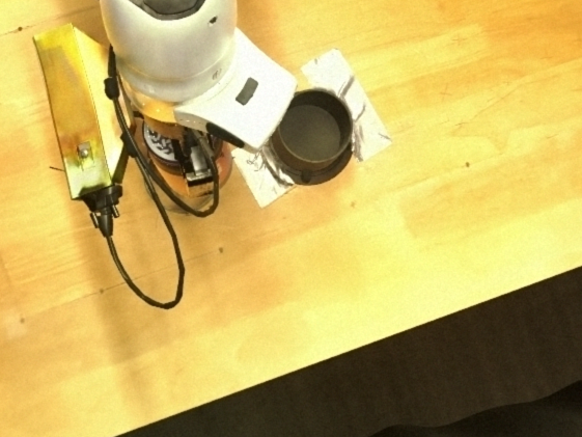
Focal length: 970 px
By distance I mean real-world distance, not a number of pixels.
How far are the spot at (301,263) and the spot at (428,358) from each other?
93.2 cm
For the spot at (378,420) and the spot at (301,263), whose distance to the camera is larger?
The spot at (378,420)
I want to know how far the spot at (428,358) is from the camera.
192.0 cm
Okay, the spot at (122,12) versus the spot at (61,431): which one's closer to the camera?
The spot at (122,12)
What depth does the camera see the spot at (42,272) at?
103.0 cm
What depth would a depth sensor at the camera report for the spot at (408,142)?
108.5 cm
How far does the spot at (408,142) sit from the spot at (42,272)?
42.5 cm
